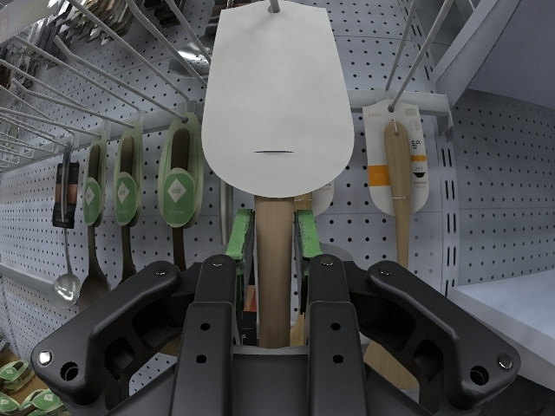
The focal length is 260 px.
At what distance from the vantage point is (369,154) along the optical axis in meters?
0.295

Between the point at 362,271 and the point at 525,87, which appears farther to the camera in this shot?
the point at 525,87

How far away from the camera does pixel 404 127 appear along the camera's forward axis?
27.3cm

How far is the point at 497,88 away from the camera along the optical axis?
0.966 ft

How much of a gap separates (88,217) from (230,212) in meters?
0.246

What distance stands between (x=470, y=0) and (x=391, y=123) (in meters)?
0.292

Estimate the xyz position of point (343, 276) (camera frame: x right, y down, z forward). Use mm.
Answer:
(21, 21, 77)

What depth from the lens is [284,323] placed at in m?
0.103

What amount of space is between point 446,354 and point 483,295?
0.308 meters

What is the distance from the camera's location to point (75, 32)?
14.49 inches

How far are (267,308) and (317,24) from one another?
16.9 cm

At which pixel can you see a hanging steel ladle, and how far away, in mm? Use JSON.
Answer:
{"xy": [65, 177], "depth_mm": 355}

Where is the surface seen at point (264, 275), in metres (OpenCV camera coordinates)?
(-0.006, 0.029, 0.107)

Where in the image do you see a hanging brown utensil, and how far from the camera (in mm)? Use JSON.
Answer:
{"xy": [177, 154], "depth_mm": 319}

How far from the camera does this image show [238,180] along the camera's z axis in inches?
4.50

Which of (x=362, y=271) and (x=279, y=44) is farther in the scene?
(x=279, y=44)

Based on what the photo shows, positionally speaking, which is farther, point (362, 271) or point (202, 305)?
point (362, 271)

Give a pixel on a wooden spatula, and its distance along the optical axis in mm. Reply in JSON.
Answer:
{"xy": [294, 118], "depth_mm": 121}

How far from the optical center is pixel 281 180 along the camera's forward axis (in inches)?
4.49

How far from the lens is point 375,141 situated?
293 millimetres
